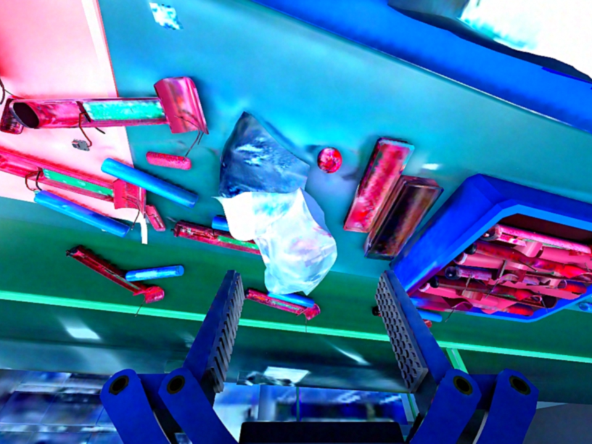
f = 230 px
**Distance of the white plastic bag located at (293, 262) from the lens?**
37.3 cm

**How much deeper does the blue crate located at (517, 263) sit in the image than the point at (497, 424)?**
33.0 cm

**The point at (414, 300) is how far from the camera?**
52.2 cm

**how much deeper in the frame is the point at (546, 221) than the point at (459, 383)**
27.5 cm

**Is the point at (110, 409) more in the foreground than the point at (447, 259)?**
yes

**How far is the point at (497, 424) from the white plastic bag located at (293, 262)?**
30.7 cm

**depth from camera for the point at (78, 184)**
39.1 cm

